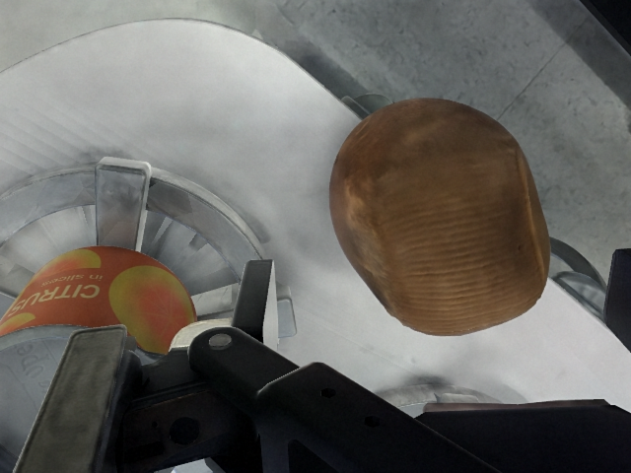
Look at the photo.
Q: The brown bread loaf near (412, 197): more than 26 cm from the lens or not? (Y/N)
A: N.
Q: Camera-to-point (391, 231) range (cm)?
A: 18.0
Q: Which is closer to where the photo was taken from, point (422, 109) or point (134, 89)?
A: point (422, 109)
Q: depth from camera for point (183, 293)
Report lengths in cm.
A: 21.7
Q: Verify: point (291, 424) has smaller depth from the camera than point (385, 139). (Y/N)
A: Y.
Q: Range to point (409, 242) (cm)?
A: 18.0
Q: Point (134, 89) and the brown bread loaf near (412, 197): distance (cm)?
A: 11.2
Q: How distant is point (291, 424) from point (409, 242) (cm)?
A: 10.0
